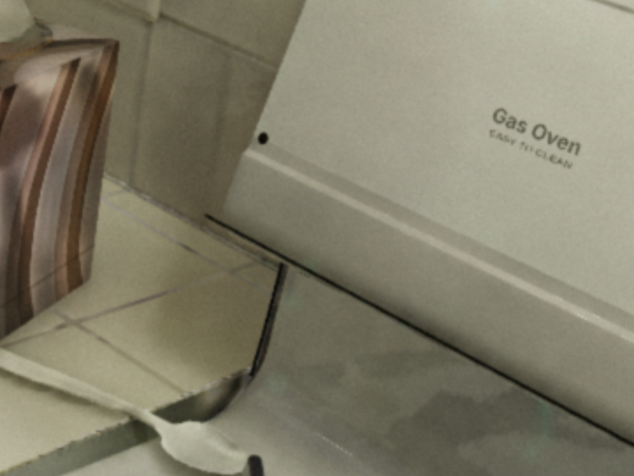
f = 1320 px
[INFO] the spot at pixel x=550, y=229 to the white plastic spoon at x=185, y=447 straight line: 0.21 metres
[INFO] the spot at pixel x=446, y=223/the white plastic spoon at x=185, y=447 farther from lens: the white plastic spoon at x=185, y=447
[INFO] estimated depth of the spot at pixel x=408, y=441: 0.59 metres
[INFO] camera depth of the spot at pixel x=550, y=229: 0.48 metres
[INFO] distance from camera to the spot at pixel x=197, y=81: 0.76 metres
